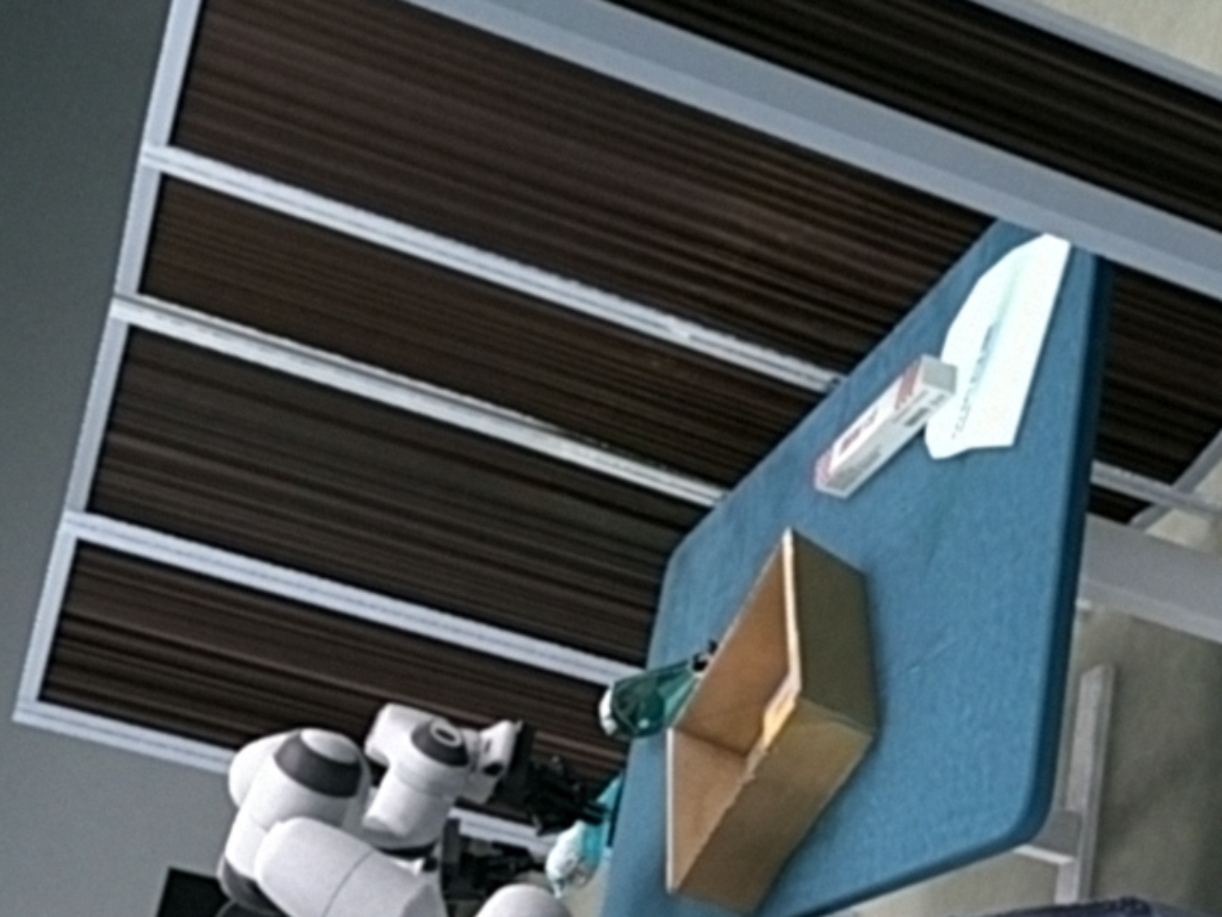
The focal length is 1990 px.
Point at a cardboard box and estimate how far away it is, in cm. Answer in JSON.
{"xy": [798, 620], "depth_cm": 227.4}
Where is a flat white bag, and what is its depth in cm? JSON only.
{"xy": [986, 399], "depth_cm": 218.7}
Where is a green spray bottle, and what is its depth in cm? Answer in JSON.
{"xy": [627, 715], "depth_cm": 304.5}
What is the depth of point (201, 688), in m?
3.630
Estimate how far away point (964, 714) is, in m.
2.028
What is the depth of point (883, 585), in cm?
235.4
